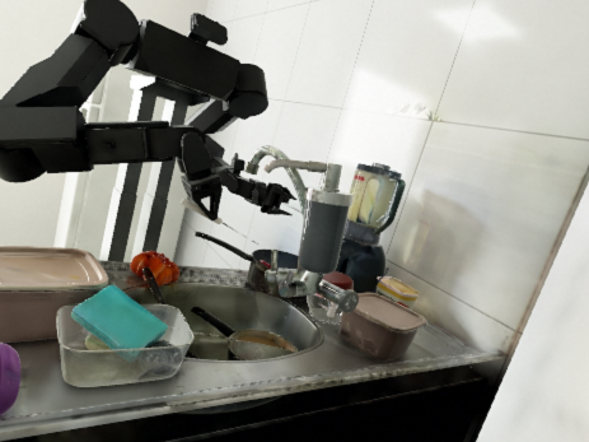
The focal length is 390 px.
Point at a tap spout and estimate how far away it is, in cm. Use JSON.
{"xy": [255, 166], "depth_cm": 69.9}
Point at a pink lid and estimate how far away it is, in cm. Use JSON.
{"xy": [31, 275], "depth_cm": 56.5}
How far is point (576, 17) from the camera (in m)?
0.911
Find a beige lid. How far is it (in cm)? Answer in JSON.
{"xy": [391, 316], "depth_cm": 85.2}
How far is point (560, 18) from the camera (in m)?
0.941
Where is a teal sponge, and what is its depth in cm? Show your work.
Location: (131, 324)
Edges: (103, 342), (134, 301)
Apparent size = sqrt((134 - 103)**2 + (342 - 301)**2) = 51 px
Physical size ~ 7.2 cm
Depth = focal length * physical size / apparent size = 390 * 7.2 / 51 = 55.1 cm
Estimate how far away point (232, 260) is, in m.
2.150
